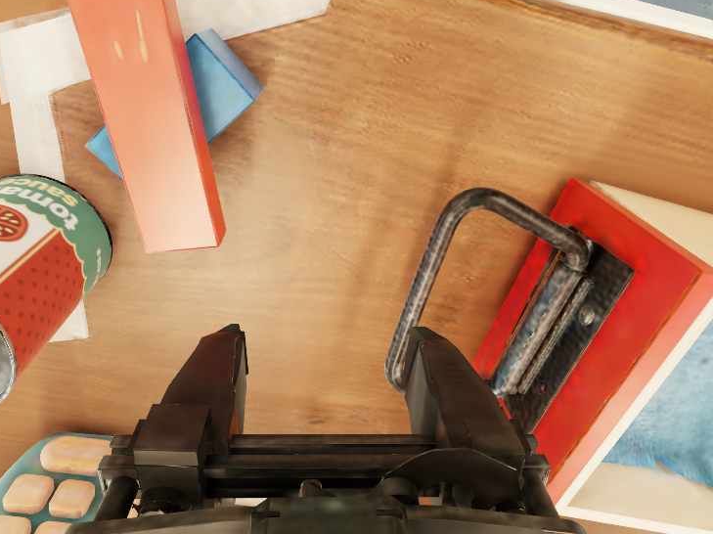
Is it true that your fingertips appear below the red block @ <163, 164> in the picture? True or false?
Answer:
True
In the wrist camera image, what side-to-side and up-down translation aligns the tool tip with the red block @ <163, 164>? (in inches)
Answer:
Left 2.2 inches, up 1.8 inches
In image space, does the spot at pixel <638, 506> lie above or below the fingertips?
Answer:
Below
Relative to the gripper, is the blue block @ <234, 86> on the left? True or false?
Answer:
True
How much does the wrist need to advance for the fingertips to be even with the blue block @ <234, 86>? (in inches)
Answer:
Around 2.1 inches
